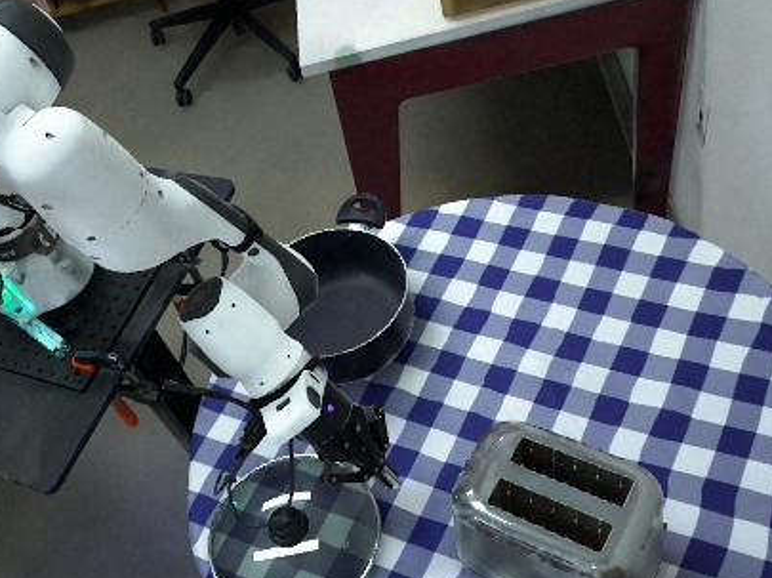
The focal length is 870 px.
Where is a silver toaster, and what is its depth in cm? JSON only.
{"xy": [527, 506], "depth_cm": 101.2}
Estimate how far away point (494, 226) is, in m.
1.423
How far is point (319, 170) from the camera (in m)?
2.688
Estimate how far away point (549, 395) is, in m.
1.230
